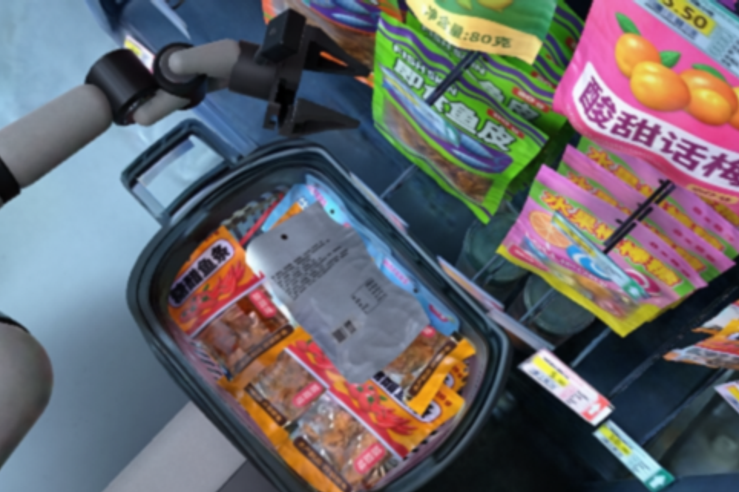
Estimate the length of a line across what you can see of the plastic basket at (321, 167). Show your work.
Actual size ≈ 60.4 cm
Edges: (142, 152), (445, 467)
Size in pixels = sqrt((445 - 142)^2 + (467 - 152)^2) = 437 px
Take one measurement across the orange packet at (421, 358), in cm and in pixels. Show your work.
Actual size ≈ 6.7 cm
Edges: (409, 346), (443, 380)
Size in pixels = sqrt((443 - 409)^2 + (380 - 346)^2) = 48 px
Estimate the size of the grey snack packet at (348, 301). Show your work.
Actual size ≈ 26.5 cm
Edges: (280, 222), (397, 358)
Size in pixels = sqrt((397 - 280)^2 + (358 - 222)^2) = 179 px
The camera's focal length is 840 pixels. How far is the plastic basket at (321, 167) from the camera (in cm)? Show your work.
Depth = focal length * actual size / size in pixels = 840 * 60.4 / 437 = 116.1 cm
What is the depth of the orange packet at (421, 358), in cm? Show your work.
Depth = focal length * actual size / size in pixels = 840 * 6.7 / 48 = 117.2 cm
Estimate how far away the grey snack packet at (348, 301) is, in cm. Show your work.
Depth = focal length * actual size / size in pixels = 840 * 26.5 / 179 = 124.4 cm
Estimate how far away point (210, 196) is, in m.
1.189
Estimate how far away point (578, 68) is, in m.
0.612
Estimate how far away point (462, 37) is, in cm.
66.5
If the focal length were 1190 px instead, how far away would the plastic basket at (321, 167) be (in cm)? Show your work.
Depth = focal length * actual size / size in pixels = 1190 * 60.4 / 437 = 164.5 cm
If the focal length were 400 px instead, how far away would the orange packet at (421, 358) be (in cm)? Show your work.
Depth = focal length * actual size / size in pixels = 400 * 6.7 / 48 = 55.8 cm
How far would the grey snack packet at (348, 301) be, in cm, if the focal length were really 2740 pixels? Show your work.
Depth = focal length * actual size / size in pixels = 2740 * 26.5 / 179 = 405.6 cm
